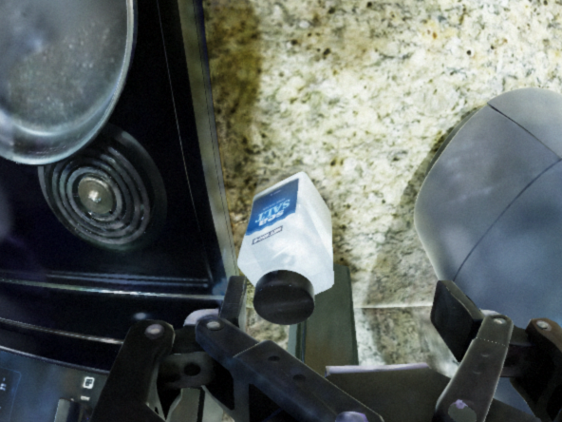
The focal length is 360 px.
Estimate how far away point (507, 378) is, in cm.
19.9
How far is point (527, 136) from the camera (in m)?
0.24
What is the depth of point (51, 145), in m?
0.32
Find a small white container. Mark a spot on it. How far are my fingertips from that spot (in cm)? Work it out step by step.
Where the fingertips would meet: at (340, 285), depth ≈ 16.8 cm
Small white container: at (283, 230), depth ≈ 33.2 cm
Ahead = object depth - fingertip depth = 33.2 - 16.8 = 16.4 cm
Right of the fingertips ≈ -3.1 cm
Down from the fingertips ≈ -2.4 cm
Distance = sqrt(ahead^2 + right^2 + down^2) = sqrt(16.4^2 + (-3.1)^2 + (-2.4)^2) = 16.9 cm
